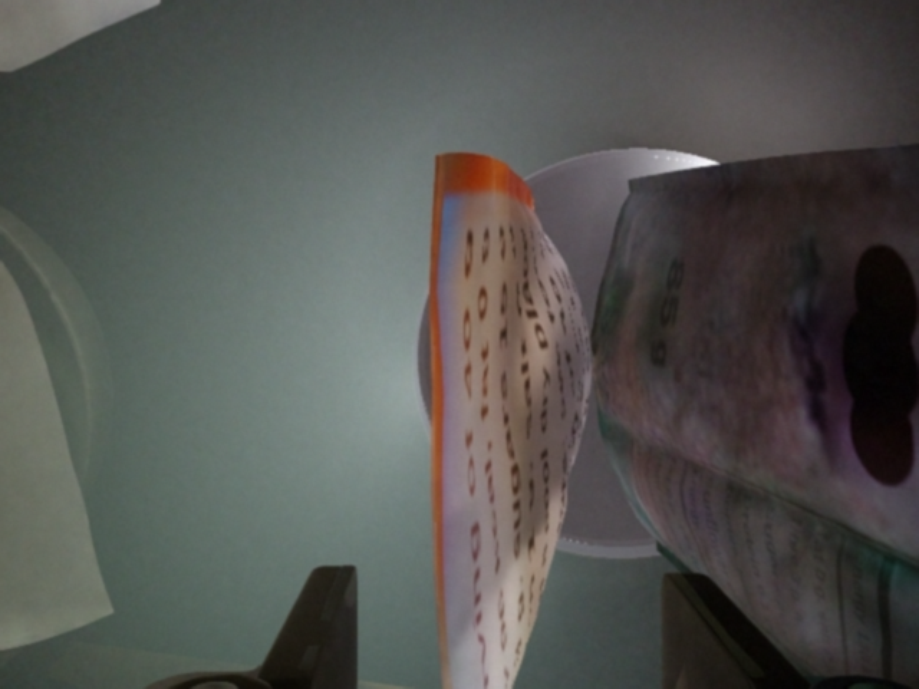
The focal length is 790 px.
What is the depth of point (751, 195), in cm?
19.6
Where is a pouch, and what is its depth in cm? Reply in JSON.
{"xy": [487, 276], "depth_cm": 13.9}
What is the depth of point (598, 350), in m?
0.272
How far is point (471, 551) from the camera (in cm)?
13.3
